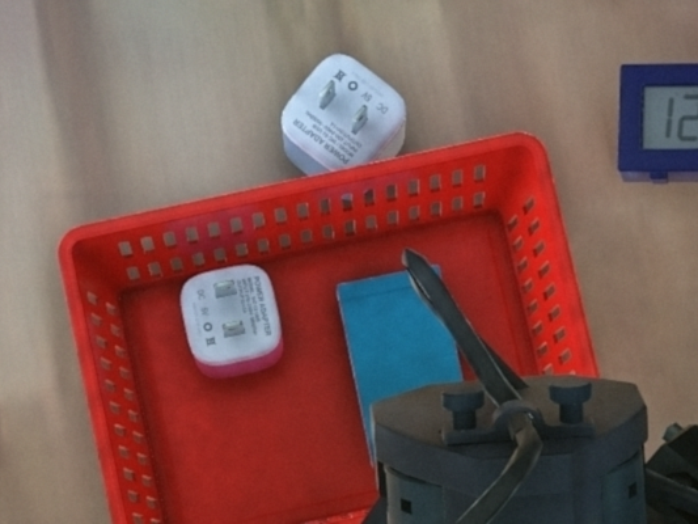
How far does the camera sit from the spot at (152, 245)?
[A] 2811mm
[B] 4766mm
[C] 978mm
[D] 1658mm
[C] 978mm
How far does the adapter @ (346, 117) lie from the point of view of this shot?
[A] 943mm
[B] 481mm
[C] 246mm
[D] 1847mm
[A] 943mm
How far back from the lens is the spot at (635, 115)?
[A] 900mm
[B] 3477mm
[C] 1412mm
[D] 2216mm
[A] 900mm
